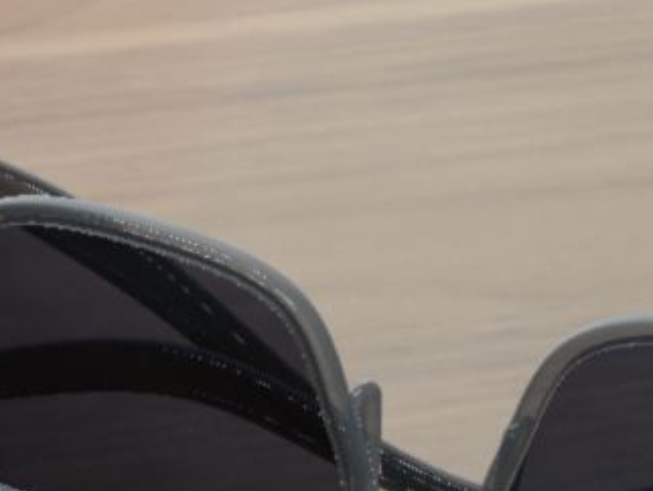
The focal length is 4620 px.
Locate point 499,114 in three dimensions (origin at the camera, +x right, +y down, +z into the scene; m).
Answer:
(0.024, -0.018, 0.641)

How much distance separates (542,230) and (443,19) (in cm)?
6.6

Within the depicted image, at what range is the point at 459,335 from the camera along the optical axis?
0.586 metres

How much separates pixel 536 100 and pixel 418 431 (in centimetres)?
9.2

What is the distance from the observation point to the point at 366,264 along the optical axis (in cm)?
60.3

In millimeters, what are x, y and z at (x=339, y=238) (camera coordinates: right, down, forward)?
(2, -1, 610)

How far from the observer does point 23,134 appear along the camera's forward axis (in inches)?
25.12

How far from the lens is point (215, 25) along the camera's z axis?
668 mm

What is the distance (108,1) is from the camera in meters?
0.676

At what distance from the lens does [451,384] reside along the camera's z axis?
1.888 feet

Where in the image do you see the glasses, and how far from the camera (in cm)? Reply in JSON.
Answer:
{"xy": [45, 392], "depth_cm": 53.3}

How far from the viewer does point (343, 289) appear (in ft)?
1.961

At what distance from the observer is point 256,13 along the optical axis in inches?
26.44

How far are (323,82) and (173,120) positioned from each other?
0.024 metres
